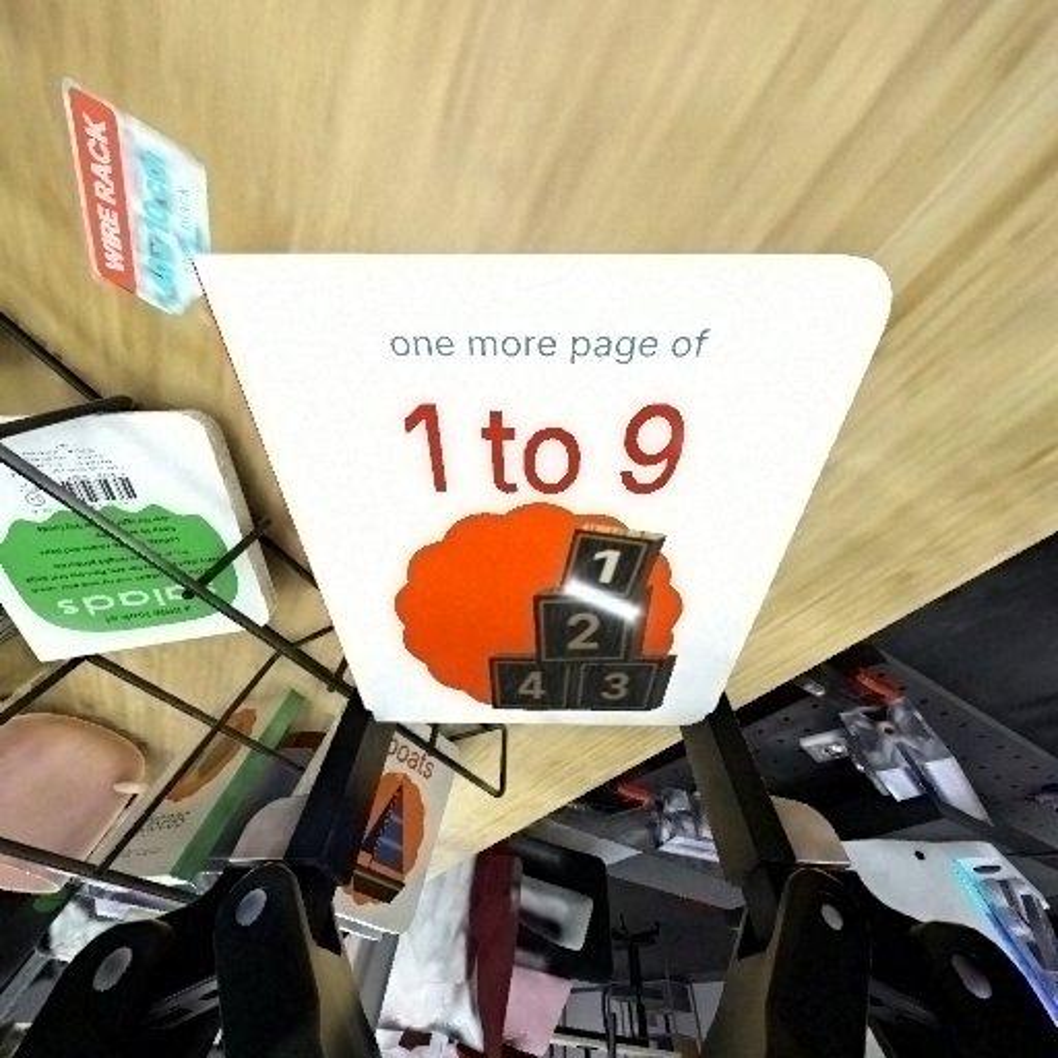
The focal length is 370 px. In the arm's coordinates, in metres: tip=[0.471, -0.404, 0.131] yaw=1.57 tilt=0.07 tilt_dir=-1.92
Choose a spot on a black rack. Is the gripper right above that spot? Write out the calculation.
Black rack: at (13, 459)
Going straight down, the gripper lands at: (544, 538)
Offset right in the picture: about -0.156 m
Offset up in the picture: about 0.058 m
Picture right, in the arm's axes = (cos(yaw), sin(yaw)) = (cos(1.57), sin(1.57)) = (0.001, 1.000)
Picture up, in the arm's axes = (-sin(yaw), cos(yaw)) = (-1.000, 0.001)
Move = offset right * picture right + offset up * picture up = -0.156 * (0.001, 1.000) + 0.058 * (-1.000, 0.001) = (-0.058, -0.156) m
New position = tip + move = (0.471, -0.404) + (-0.058, -0.156) = (0.413, -0.560) m
Length of the move = sqrt((-0.058)^2 + (-0.156)^2) = 0.166 m
Lined up (within 0.02 m)? 0.166 >= 0.02, so no
